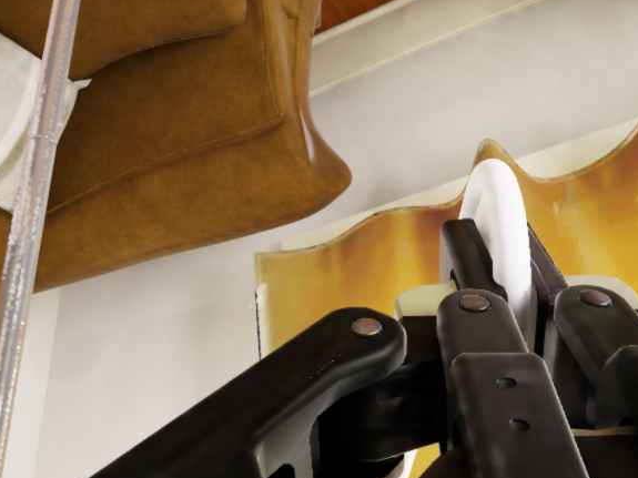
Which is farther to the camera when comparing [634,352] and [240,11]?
[240,11]

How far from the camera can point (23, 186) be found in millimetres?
652

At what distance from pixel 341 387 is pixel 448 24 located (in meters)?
1.854

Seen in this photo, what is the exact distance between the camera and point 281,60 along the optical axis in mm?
1480

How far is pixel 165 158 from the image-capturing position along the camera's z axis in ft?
4.923

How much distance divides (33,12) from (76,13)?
2.375ft

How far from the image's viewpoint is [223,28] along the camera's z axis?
4.827ft

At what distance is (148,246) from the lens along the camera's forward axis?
157.0 cm

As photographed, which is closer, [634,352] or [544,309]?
[634,352]

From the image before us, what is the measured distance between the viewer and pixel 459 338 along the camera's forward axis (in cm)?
11.9

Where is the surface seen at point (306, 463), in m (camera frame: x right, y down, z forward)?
(-0.002, 0.030, 0.110)

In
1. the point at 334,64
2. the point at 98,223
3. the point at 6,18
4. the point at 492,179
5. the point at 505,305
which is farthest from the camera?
the point at 334,64

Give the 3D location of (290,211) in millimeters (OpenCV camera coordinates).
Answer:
(-52, -50, 1478)

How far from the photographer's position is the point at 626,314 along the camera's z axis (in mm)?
124

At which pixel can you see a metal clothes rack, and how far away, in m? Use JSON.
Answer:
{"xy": [6, 377], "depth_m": 0.571}

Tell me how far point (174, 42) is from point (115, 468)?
1554 mm

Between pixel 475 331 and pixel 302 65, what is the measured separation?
1.511 meters

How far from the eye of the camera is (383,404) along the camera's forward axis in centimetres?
12.3
